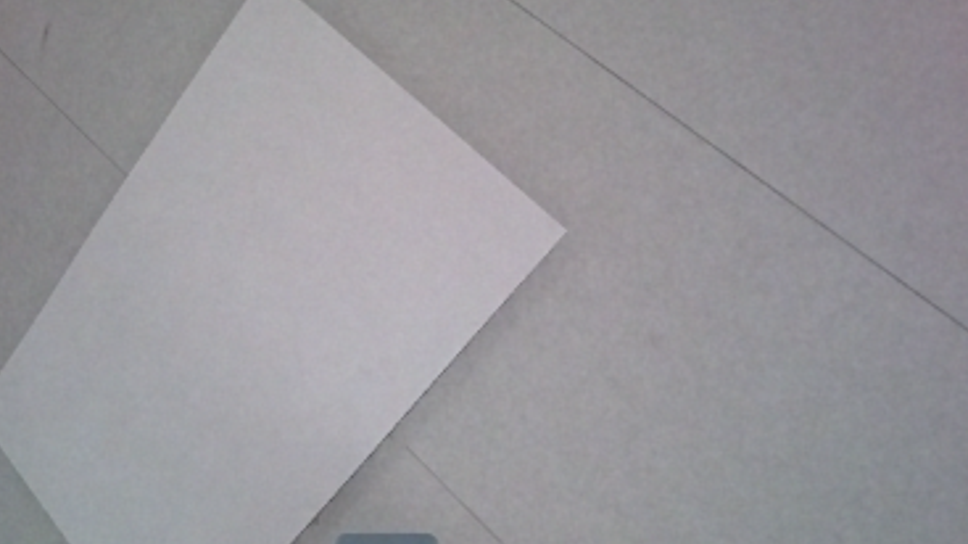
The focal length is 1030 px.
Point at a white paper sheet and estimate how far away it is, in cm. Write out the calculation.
Location: (164, 339)
Opposite edges: (52, 517), (418, 100)
Size in pixels = √((418 − 52)² + (517 − 100)²) = 555 px
True size ≈ 14.4 cm
Depth = focal length × true size ÷ size in pixels = 1030 × 14.4 ÷ 555 = 26.7 cm
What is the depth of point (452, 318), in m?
0.226
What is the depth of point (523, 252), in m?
0.220
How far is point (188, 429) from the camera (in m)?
0.256
